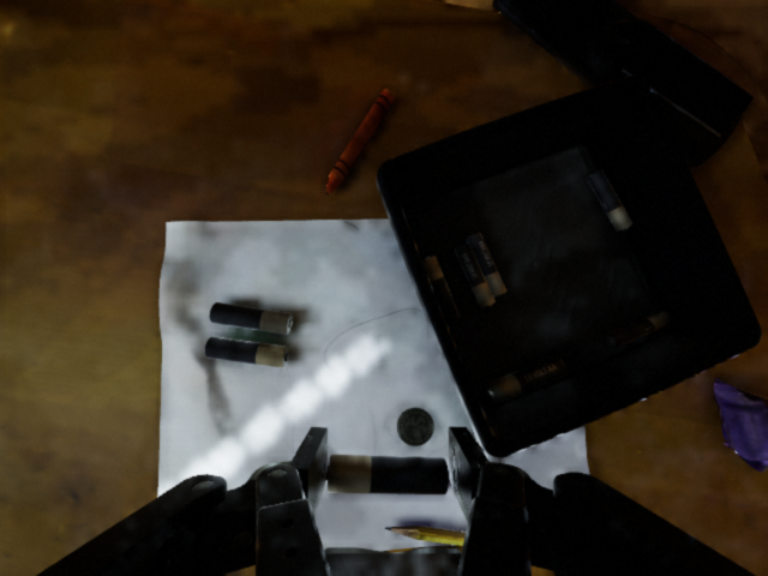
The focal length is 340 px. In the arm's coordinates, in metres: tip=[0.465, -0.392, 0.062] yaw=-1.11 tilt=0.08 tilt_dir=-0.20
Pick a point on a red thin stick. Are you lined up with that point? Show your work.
Red thin stick: pixel (348, 156)
Spot straight below the gripper: (381, 402)
Error right in the picture ≈ -0.022 m
Error up in the picture ≈ 0.166 m
Picture right, in the arm's axes = (cos(yaw), sin(yaw)) = (cos(-1.11), sin(-1.11)) = (0.445, -0.896)
Picture up, in the arm's axes = (-sin(yaw), cos(yaw)) = (0.896, 0.445)
Move = error right · picture right + error up · picture up = -0.022 · (0.445, -0.896) + 0.166 · (0.896, 0.445) = (0.139, 0.094) m
Target = tip + move = (0.465, -0.392) + (0.139, 0.094) = (0.604, -0.298) m
Length of the move = √(0.139² + 0.094²) = 0.168 m
Lined up (within 0.02 m)? 0.168 ≥ 0.02, so no
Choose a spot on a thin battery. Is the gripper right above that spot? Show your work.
Thin battery: pixel (598, 180)
Spot straight below the gripper: (381, 402)
Error right in the picture ≈ 0.147 m
Error up in the picture ≈ 0.147 m
Picture right, in the arm's axes = (cos(yaw), sin(yaw)) = (cos(-1.11), sin(-1.11)) = (0.445, -0.896)
Picture up, in the arm's axes = (-sin(yaw), cos(yaw)) = (0.896, 0.445)
Move = error right · picture right + error up · picture up = 0.147 · (0.445, -0.896) + 0.147 · (0.896, 0.445) = (0.197, -0.066) m
Target = tip + move = (0.465, -0.392) + (0.197, -0.066) = (0.662, -0.458) m
Length of the move = √(0.197² + (-0.066)²) = 0.208 m
Lined up (within 0.02 m)? 0.208 ≥ 0.02, so no
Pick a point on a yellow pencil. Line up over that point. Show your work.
Yellow pencil: pixel (426, 533)
Spot straight below the gripper: (381, 402)
Error right in the picture ≈ 0.028 m
Error up in the picture ≈ -0.080 m
Picture right, in the arm's axes = (cos(yaw), sin(yaw)) = (cos(-1.11), sin(-1.11)) = (0.445, -0.896)
Picture up, in the arm's axes = (-sin(yaw), cos(yaw)) = (0.896, 0.445)
Move = error right · picture right + error up · picture up = 0.028 · (0.445, -0.896) + (-0.080) · (0.896, 0.445) = (-0.059, -0.061) m
Target = tip + move = (0.465, -0.392) + (-0.059, -0.061) = (0.406, -0.453) m
Length of the move = √((-0.059)² + (-0.061)²) = 0.085 m
Lined up already (within 0.02 m)? 0.085 ≥ 0.02, so no
